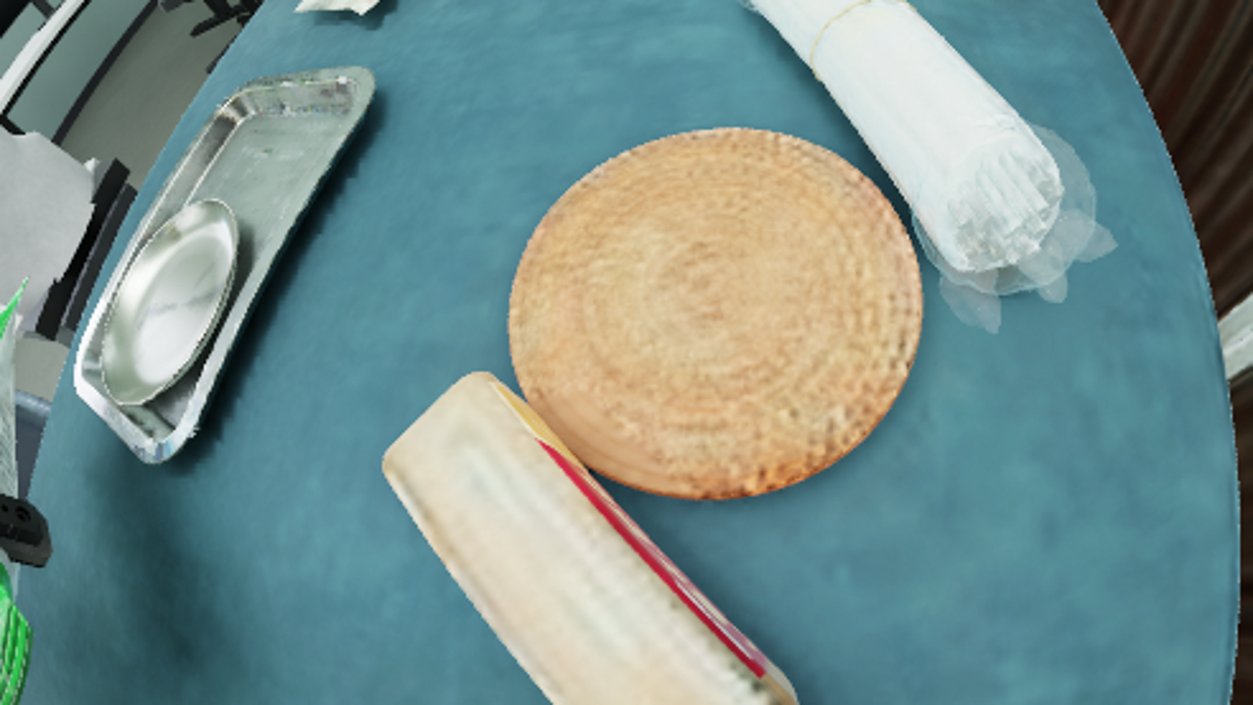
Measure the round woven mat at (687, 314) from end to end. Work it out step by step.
Real span ≈ 15.1 cm
Edges: (509, 314), (921, 314)
Apparent span = 921 - 509 = 412 px
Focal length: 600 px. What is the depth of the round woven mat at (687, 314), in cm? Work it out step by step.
Distance from the camera = focal length · real span / apparent span = 600 · 15.1 / 412 = 22.0 cm
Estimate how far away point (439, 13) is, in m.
0.343
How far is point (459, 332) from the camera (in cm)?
23.6
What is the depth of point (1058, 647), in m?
0.147
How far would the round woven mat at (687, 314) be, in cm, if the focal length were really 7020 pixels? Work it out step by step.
Distance from the camera = focal length · real span / apparent span = 7020 · 15.1 / 412 = 257.3 cm
